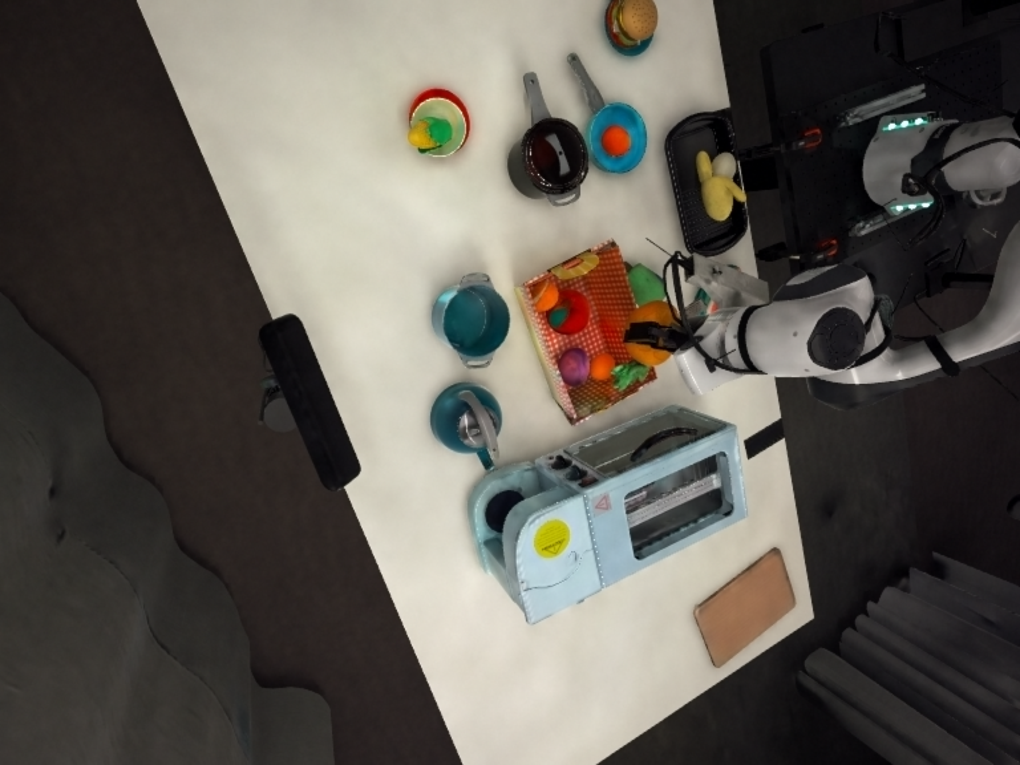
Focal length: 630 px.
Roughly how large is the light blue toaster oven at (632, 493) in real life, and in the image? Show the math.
Actual size ~ 49.5 cm
Edge pixels: (479, 563), (738, 445)
Size in pixels = sqrt((738 - 479)**2 + (563 - 445)**2) = 285 px
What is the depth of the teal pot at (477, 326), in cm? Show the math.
Actual size ~ 12.3 cm
Edge pixels: (447, 289), (500, 345)
Size in pixels = sqrt((500 - 447)**2 + (345 - 289)**2) = 77 px
Depth = focal length * actual size / size in pixels = 630 * 12.3 / 77 = 100.6 cm
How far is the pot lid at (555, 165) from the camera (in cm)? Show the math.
Actual size ~ 11.0 cm
Edge pixels: (555, 118), (555, 192)
Size in pixels = 192 - 118 = 74 px
Depth = focal length * actual size / size in pixels = 630 * 11.0 / 74 = 93.6 cm
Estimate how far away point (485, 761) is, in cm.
126.2
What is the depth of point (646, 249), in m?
1.179
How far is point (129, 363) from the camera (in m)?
1.553
